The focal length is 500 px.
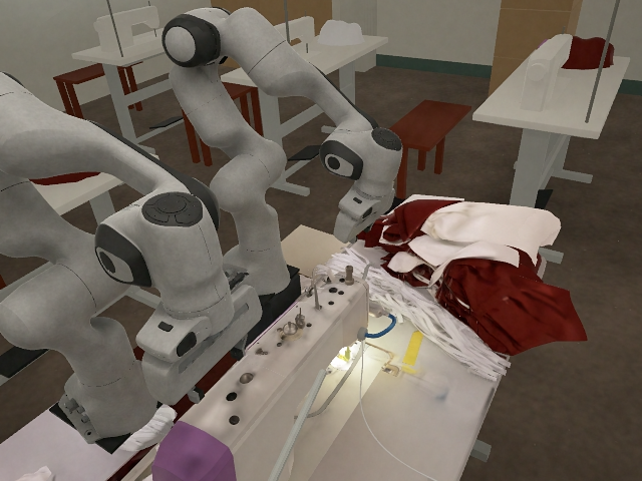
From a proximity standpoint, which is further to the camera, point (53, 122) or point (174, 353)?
point (53, 122)

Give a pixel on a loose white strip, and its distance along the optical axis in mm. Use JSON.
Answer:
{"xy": [469, 341], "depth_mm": 1167}

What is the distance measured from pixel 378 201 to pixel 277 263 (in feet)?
1.180

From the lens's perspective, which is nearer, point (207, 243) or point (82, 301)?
point (207, 243)

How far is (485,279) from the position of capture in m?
1.196

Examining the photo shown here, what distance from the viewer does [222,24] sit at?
3.378ft

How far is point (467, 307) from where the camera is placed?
1.208 metres

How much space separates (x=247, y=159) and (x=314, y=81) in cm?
23.8

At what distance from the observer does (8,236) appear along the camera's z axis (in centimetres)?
81.9

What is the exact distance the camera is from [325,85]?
1.130 meters

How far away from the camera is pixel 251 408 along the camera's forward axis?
0.779 meters

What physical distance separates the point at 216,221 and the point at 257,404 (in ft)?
0.967

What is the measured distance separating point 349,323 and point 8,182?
0.647m

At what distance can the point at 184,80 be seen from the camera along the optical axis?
43.50 inches

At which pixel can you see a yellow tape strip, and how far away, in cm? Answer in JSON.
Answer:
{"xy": [417, 338], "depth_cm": 120.8}

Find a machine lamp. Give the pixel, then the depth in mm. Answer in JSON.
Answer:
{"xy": [363, 335], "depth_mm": 1042}

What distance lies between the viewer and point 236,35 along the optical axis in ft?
3.349

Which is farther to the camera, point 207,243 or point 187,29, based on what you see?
point 187,29

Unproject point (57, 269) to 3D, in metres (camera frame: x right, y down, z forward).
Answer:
(-0.448, 0.049, 0.854)

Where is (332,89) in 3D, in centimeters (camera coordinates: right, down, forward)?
(2.6, -34.2, 113.9)
